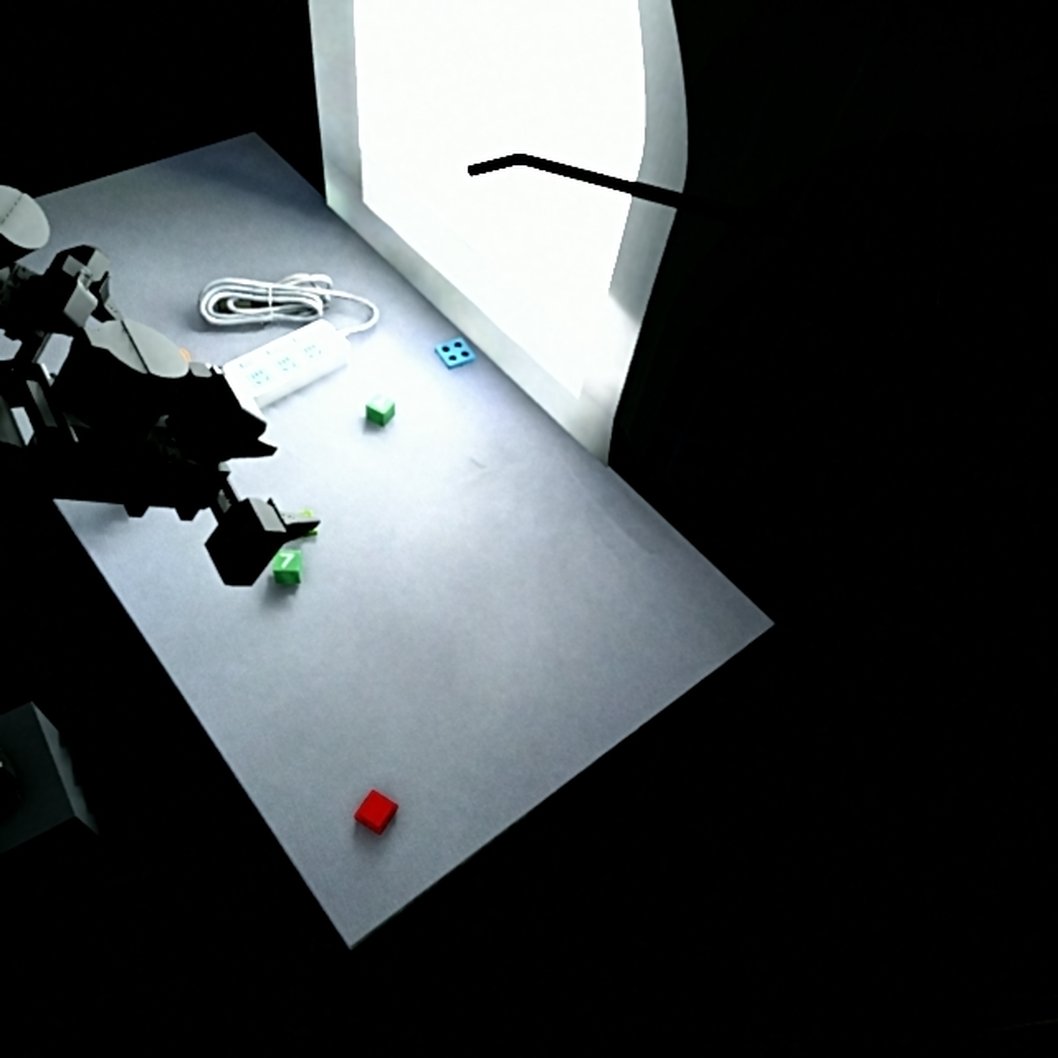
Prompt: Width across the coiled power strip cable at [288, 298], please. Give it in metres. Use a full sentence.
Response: The coiled power strip cable at [288, 298] measures 0.062 m across.

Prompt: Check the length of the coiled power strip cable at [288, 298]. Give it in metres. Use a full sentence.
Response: The estimated length of the coiled power strip cable at [288, 298] is 0.185 m.

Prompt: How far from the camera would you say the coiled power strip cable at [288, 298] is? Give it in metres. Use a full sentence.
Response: Seen from the camera, the coiled power strip cable at [288, 298] lies at a depth of 1.201 m.

